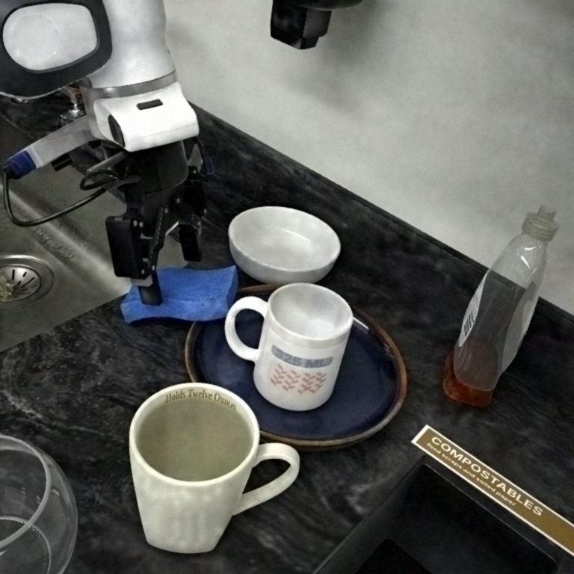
Q1. Judging by the image, how wide do you think the white mug located at [306, 353] is? Round it.
A1. Probably around 12 centimetres.

Q2. how wide would u say the dish soap bottle located at [498, 328] is
Round it.
A2. Around 7 centimetres, I'd say.

Q3. Width of the beige mug located at [195, 421] greater than 30 centimetres? (yes/no)
A3. no

Q4. how far away is the dish soap bottle located at [498, 328] from the camera in this shot
Round it.
A4. It's roughly 62 centimetres from the lens.

Q5. For the log: distance between the dish soap bottle located at [498, 328] and the white bowl located at [264, 250]? Round it.
A5. 33 centimetres

